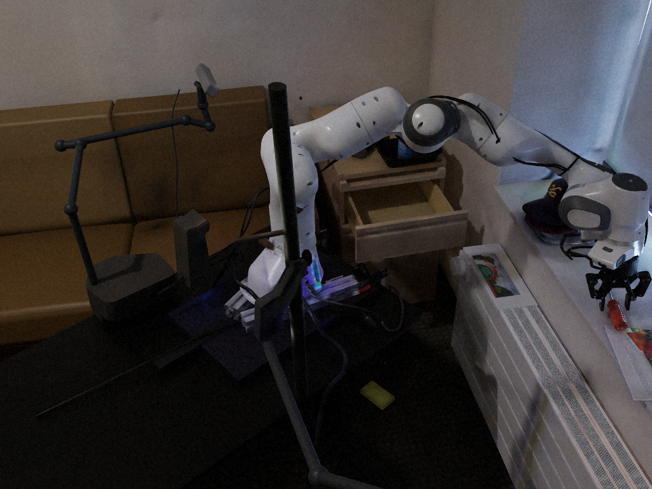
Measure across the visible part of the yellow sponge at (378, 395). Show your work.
True size ≈ 11.6 cm
Edge pixels: (365, 385), (389, 404)
Size in the image = √((389 − 365)² + (404 − 385)²) = 31 px
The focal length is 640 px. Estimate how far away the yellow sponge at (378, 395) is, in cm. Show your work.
Depth = focal length × true size ÷ size in the image = 640 × 11.6 ÷ 31 = 239.5 cm
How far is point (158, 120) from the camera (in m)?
2.421
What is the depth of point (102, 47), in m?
2.372
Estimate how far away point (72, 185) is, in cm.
152.8
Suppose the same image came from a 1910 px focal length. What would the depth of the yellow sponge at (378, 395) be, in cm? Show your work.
Depth = focal length × true size ÷ size in the image = 1910 × 11.6 ÷ 31 = 714.7 cm
